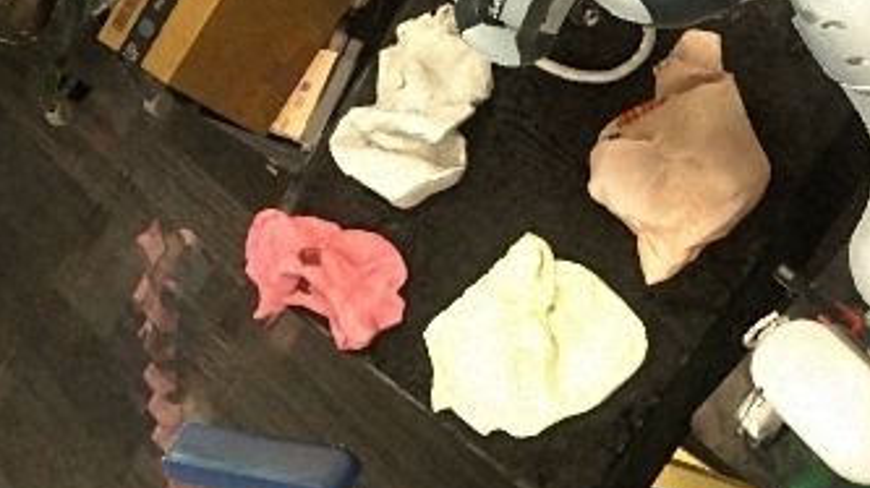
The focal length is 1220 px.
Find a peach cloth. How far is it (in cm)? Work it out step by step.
Position in the image: (709, 183)
Edge pixels: (608, 209), (742, 104)
Size in the image = √((742 - 608)² + (209 - 104)²) = 170 px
True size ≈ 17.7 cm
Depth = focal length × true size / size in the image = 1220 × 17.7 / 170 = 127.0 cm
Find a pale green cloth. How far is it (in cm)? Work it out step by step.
Position in the image: (515, 361)
Edge pixels: (459, 415), (603, 281)
Size in the image = √((603 - 459)² + (415 - 281)²) = 197 px
True size ≈ 22.6 cm
Depth = focal length × true size / size in the image = 1220 × 22.6 / 197 = 140.0 cm
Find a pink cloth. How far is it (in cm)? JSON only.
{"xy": [299, 270], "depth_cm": 151.4}
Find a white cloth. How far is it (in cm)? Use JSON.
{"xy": [406, 139], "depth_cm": 149.8}
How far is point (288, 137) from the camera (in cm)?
213.5
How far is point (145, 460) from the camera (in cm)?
289.8
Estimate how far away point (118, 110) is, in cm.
316.9
